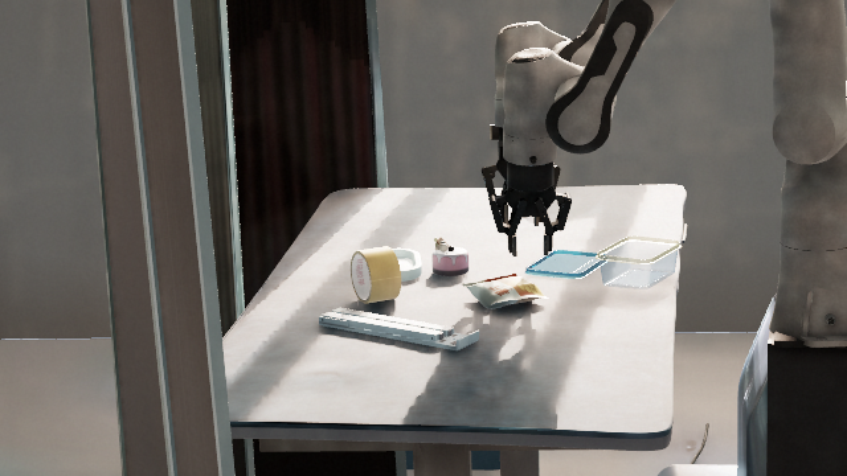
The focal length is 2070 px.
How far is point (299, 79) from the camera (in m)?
4.22
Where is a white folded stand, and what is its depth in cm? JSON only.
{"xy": [342, 317], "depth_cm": 331.6}
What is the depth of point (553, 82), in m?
3.27
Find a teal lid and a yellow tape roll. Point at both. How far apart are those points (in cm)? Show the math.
Teal lid: at (568, 261), depth ~ 365.4 cm
Yellow tape roll: at (377, 278), depth ~ 342.0 cm
Difference in the image plane ~ 33.2 cm
Depth difference = 365.4 - 342.0 = 23.4 cm
Total distance = sqrt(difference in the image plane**2 + depth difference**2) = sqrt(33.2**2 + 23.4**2) = 40.6 cm
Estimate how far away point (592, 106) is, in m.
3.17
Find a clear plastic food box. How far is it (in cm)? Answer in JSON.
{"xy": [630, 253], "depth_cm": 359.8}
